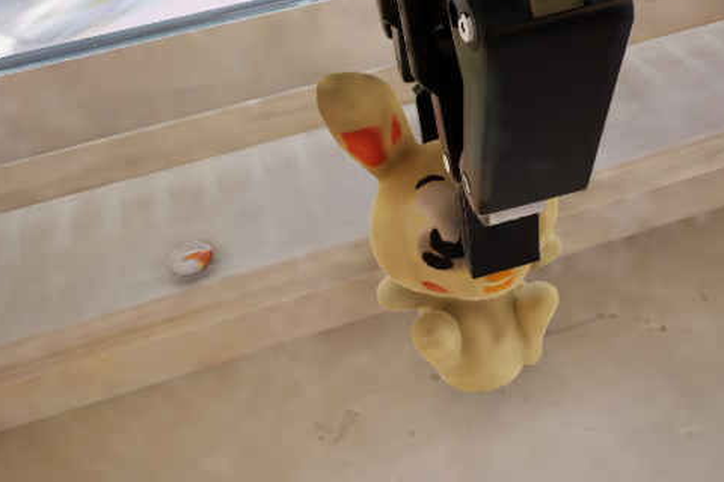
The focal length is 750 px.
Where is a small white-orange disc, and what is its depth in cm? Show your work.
Pixel: (181, 262)
Opposite edges: (169, 265), (210, 251)
Span in the image = √((210 − 169)² + (265 − 251)²) = 43 px
Actual span ≈ 1.6 cm
Distance from the camera = focal length × actual span / span in the image = 750 × 1.6 / 43 = 27.9 cm
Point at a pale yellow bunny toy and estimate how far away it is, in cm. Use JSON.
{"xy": [459, 324], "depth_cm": 24.8}
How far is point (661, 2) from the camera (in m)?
0.357
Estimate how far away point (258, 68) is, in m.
0.320
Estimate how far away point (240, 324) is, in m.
0.325
